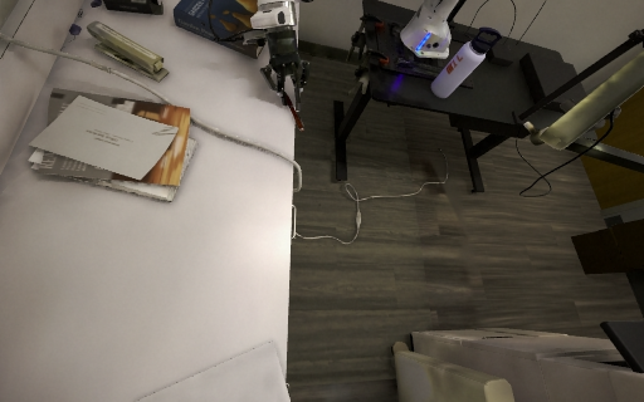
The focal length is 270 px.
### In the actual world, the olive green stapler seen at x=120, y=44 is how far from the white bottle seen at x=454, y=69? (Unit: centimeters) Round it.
around 105cm

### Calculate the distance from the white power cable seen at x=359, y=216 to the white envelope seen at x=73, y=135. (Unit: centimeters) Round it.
around 134cm

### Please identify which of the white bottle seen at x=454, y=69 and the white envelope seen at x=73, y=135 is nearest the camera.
the white envelope

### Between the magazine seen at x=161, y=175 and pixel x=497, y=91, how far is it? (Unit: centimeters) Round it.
around 141cm

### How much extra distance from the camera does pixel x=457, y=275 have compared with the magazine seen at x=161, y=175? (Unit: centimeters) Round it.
around 112cm

